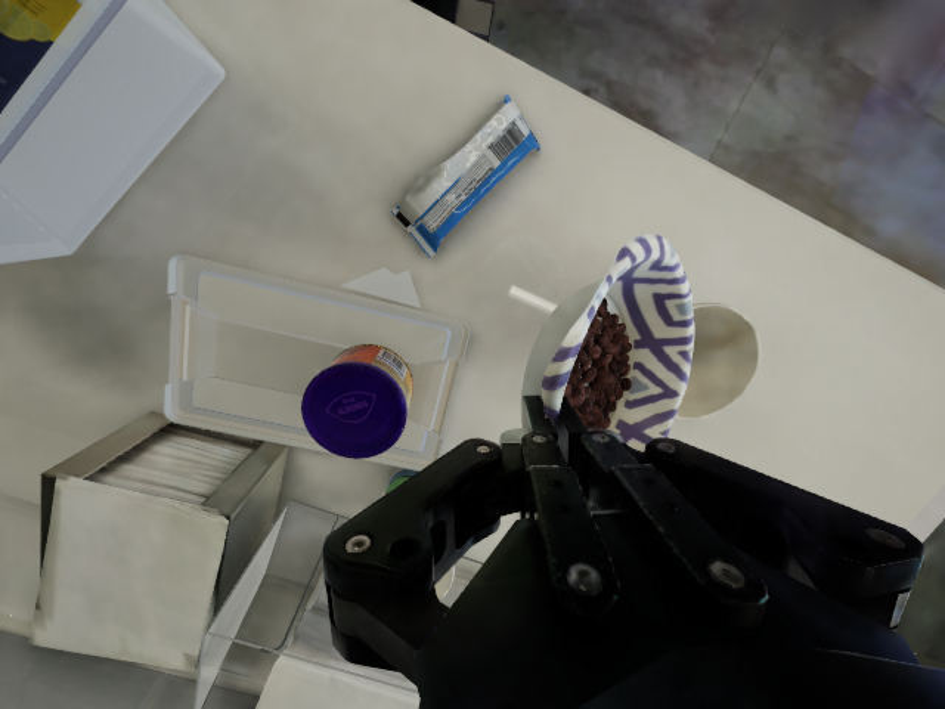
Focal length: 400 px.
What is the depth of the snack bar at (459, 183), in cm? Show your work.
Real span ~ 13.1 cm
Edges: (410, 233), (523, 121)
Span in the image = sqrt((523 - 410)**2 + (233 - 121)**2) = 159 px
Depth = focal length * real span / span in the image = 400 * 13.1 / 159 = 33.0 cm
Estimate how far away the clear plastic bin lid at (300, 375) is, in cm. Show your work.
Real span ~ 16.9 cm
Edges: (284, 444), (321, 286)
Span in the image = sqrt((321 - 284)**2 + (444 - 286)**2) = 162 px
Depth = focal length * real span / span in the image = 400 * 16.9 / 162 = 41.7 cm
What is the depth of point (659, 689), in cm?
3.8
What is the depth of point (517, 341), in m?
0.39
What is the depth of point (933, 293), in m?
0.39
